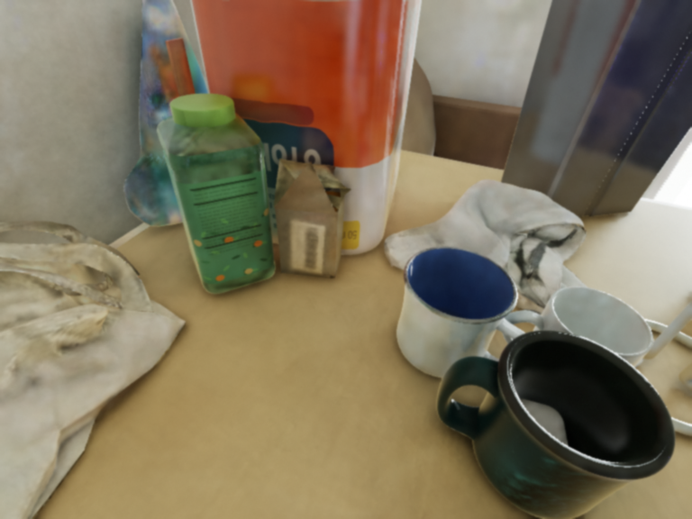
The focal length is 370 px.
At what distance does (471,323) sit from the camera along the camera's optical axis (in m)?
0.288

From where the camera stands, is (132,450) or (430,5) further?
(430,5)

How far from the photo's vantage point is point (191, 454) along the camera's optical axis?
11.15 inches

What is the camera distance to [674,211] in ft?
2.030

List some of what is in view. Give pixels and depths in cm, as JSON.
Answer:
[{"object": "white mug", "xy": [466, 323], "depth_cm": 28.7}, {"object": "dark green mug", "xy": [522, 453], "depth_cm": 23.5}, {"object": "green bottle", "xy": [196, 162], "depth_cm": 31.8}, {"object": "small brown carton", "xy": [315, 232], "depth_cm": 40.6}]

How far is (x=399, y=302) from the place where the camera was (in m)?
0.421

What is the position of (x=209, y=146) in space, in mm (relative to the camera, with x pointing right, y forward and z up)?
(-120, 322, 99)

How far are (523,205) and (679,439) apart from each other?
0.284m

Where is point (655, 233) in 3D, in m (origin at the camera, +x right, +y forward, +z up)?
(0.473, 0.561, 0.039)

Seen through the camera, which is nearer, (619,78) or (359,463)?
(359,463)

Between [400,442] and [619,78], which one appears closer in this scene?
[400,442]

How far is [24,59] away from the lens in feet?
1.179

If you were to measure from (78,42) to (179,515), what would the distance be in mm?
472

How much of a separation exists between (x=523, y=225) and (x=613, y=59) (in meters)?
0.205

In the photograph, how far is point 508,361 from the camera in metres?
0.253

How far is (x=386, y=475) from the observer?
27.8cm

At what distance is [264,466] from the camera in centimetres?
27.9

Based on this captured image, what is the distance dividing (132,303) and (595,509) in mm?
418
